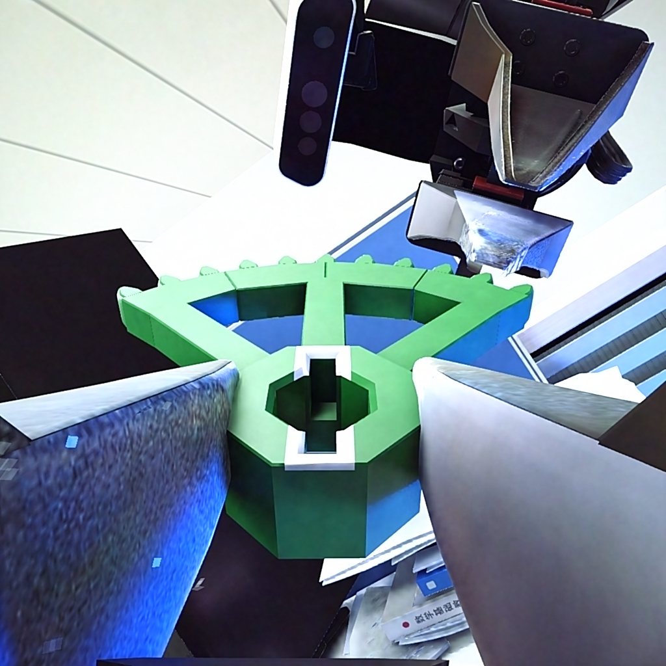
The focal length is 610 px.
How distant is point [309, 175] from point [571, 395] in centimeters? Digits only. 21.3
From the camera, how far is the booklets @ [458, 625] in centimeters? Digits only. 63.7
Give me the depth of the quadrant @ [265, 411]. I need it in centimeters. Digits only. 8.8
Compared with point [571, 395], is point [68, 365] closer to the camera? No
